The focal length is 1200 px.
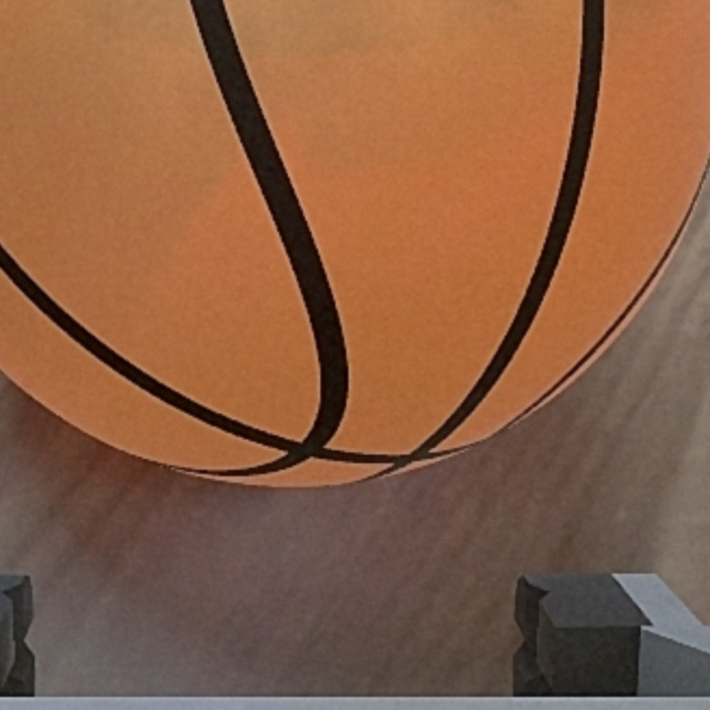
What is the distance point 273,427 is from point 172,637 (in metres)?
0.066

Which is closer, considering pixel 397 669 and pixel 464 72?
pixel 464 72

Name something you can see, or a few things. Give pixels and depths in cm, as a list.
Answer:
- orange ball (137, 66): 11.9 cm

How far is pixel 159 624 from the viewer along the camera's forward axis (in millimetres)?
194

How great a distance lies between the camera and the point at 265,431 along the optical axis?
14.3 cm

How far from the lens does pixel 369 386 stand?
0.138m

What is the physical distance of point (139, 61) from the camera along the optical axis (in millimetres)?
118

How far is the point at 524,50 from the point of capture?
4.85 inches

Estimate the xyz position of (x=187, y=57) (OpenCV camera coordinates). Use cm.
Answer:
(-1.7, -3.0, 11.8)

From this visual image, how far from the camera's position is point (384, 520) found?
20.6 cm

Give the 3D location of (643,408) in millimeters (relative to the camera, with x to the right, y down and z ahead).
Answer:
(51, 9, 219)

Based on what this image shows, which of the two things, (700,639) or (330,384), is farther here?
(330,384)

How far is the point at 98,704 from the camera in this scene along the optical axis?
8.1 cm

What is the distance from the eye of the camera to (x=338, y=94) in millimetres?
119

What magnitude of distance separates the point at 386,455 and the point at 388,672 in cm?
5.5

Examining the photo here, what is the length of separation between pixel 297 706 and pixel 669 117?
87 millimetres
